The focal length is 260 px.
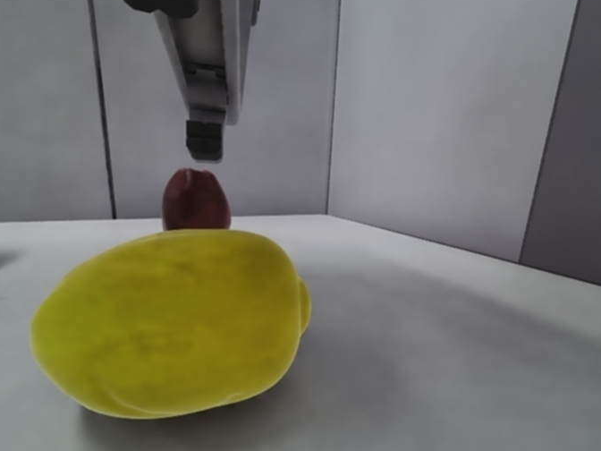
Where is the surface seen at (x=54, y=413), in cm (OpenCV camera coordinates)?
(-7.9, 6.1, 8.7)

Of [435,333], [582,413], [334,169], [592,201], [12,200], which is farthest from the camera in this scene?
[334,169]

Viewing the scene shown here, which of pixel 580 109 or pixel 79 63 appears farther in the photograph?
pixel 79 63

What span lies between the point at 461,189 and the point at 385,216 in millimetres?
137

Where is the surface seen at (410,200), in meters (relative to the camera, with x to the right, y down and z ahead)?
(0.169, -0.036, 0.394)

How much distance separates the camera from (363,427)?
82 mm

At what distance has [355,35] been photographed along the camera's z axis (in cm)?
50.4

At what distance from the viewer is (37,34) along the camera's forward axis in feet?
1.23

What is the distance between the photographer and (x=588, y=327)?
0.476 ft

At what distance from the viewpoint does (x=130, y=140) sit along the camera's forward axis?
43.4cm

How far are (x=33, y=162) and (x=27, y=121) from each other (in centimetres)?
5.4

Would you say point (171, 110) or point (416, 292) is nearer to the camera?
point (416, 292)

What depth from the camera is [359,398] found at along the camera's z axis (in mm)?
93

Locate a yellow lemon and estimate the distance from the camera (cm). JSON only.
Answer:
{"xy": [93, 337], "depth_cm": 6.3}

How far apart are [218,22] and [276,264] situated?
4.82 inches

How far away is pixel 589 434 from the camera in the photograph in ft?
0.26

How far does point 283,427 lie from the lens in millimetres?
82

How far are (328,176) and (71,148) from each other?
1.453 ft
